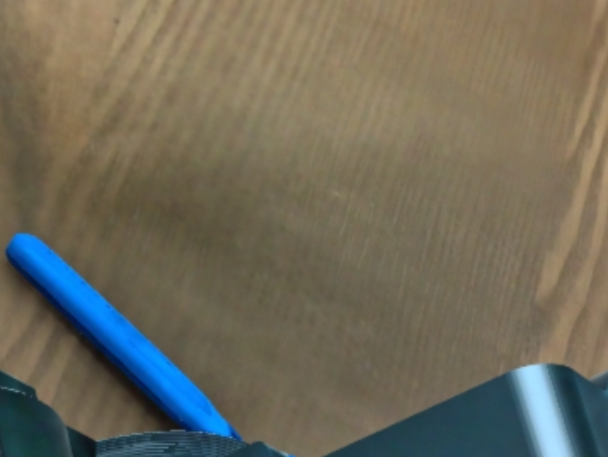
* **the surface at (281,306) z distance from camera:** 1058 mm
* **camera depth of the blue razor @ (86,299):** 987 mm
* **est. distance the blue razor @ (86,299) to the surface at (263,21):** 182 mm
* **the surface at (542,77) depth from viewpoint:** 1208 mm
* **distant one of the surface at (263,21), the surface at (540,389):** The surface at (263,21)
* **the surface at (329,161) distance from lens:** 1111 mm
* **the surface at (409,16) distance to camera:** 1182 mm
